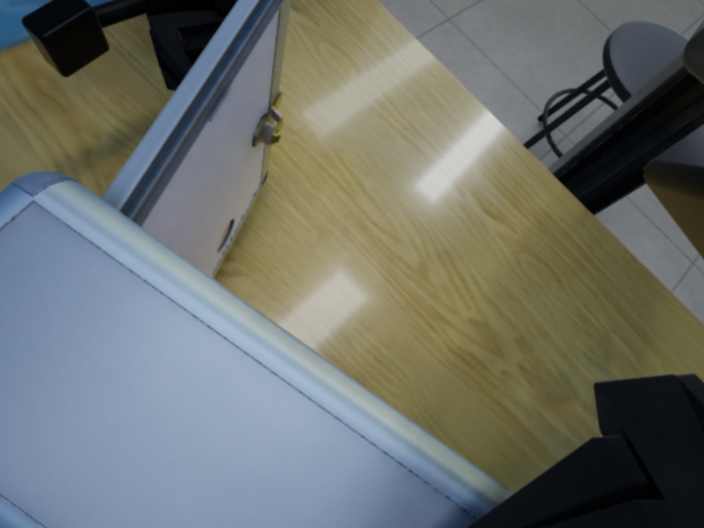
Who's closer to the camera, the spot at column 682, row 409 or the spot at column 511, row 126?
the spot at column 682, row 409
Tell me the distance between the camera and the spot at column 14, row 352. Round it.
approximately 13 cm
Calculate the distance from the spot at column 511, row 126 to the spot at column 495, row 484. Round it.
approximately 161 cm
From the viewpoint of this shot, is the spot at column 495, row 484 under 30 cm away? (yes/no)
yes
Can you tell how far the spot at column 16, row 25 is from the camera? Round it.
approximately 46 cm
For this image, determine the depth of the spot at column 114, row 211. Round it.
approximately 16 cm
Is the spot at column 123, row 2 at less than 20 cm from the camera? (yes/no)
no
